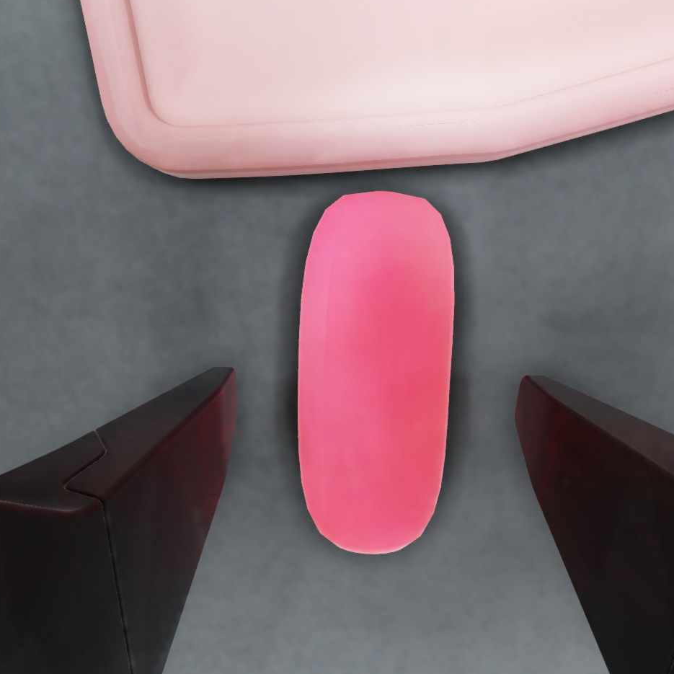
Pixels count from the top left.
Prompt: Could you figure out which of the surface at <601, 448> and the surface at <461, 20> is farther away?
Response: The surface at <461, 20>.

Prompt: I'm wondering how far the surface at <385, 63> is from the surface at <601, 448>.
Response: Around 8 cm.

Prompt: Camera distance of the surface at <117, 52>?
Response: Around 11 cm.

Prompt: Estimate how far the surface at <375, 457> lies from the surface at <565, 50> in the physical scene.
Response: Around 9 cm.

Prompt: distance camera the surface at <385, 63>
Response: Around 11 cm.

